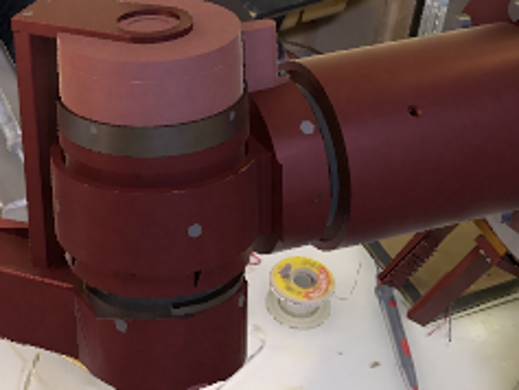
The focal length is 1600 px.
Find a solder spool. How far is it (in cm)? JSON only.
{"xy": [309, 294], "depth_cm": 124.0}
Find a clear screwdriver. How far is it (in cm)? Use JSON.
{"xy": [1, 110], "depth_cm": 130.0}
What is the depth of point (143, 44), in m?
0.708
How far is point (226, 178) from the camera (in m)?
0.712
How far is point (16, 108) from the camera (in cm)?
133.4
